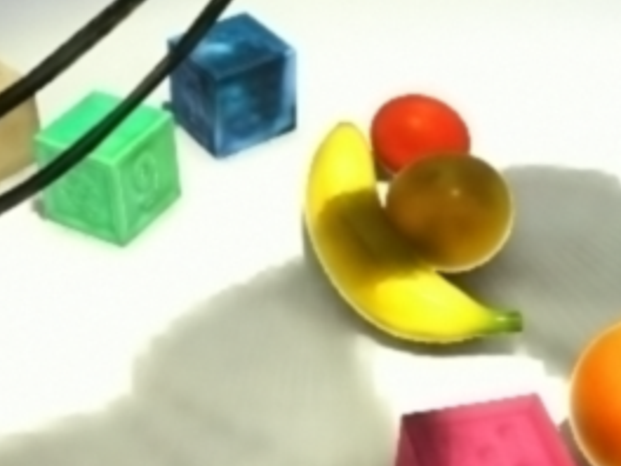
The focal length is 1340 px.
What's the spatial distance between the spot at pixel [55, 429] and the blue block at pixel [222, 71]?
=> The distance is about 23.6 cm.
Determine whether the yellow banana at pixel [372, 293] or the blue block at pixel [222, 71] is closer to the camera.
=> Closer: the yellow banana
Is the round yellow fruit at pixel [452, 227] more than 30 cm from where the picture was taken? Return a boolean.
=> true
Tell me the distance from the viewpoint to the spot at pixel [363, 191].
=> 67.5 cm from the camera.
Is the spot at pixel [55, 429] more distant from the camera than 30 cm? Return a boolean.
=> true
